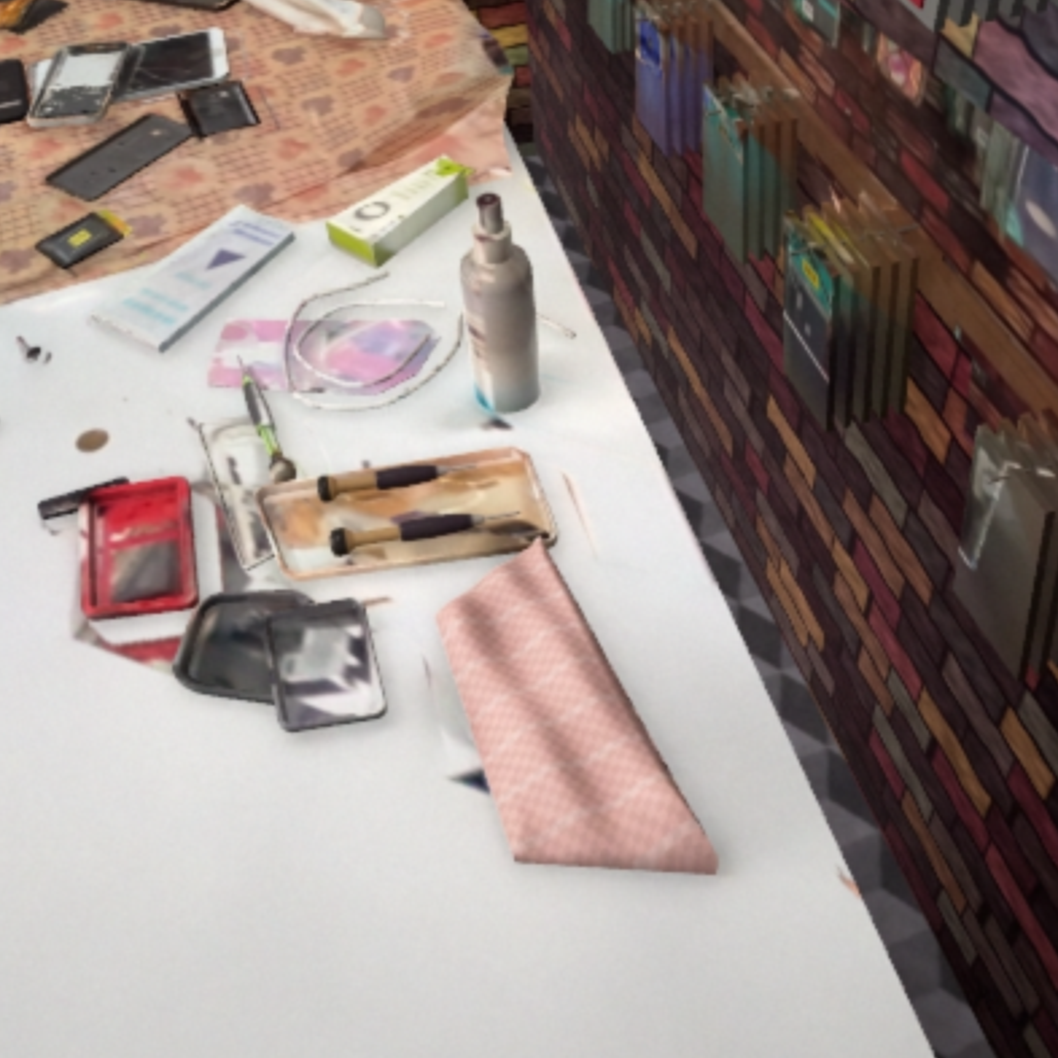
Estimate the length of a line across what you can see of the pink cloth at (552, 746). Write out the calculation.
Real size ≈ 9.2 cm
Opposite edges: (487, 783), (632, 702)
Apparent size = √((632 - 487)² + (783 - 702)²) = 166 px
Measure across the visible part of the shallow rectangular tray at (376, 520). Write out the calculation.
Real size ≈ 18.3 cm
Opposite edges: (269, 537), (543, 494)
Apparent size = √((543 - 269)² + (537 - 494)²) = 277 px
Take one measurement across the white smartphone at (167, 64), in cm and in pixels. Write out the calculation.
Real size ≈ 10.4 cm
Opposite edges: (124, 73), (228, 53)
Apparent size = √((228 - 124)² + (73 - 53)²) = 106 px
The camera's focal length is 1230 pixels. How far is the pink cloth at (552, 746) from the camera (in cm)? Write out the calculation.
Depth = focal length × real size / apparent size = 1230 × 9.2 / 166 = 68.2 cm
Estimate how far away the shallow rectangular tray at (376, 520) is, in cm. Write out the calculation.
Depth = focal length × real size / apparent size = 1230 × 18.3 / 277 = 81.3 cm
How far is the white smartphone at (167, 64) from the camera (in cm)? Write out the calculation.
Depth = focal length × real size / apparent size = 1230 × 10.4 / 106 = 120.7 cm
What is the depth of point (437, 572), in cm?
79.7
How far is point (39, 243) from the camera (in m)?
1.04
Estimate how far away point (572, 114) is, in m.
2.09
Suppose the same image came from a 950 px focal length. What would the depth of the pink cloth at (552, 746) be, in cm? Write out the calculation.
Depth = focal length × real size / apparent size = 950 × 9.2 / 166 = 52.7 cm
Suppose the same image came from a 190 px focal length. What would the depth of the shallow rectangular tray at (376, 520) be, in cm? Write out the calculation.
Depth = focal length × real size / apparent size = 190 × 18.3 / 277 = 12.6 cm
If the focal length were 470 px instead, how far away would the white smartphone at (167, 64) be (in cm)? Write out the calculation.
Depth = focal length × real size / apparent size = 470 × 10.4 / 106 = 46.1 cm
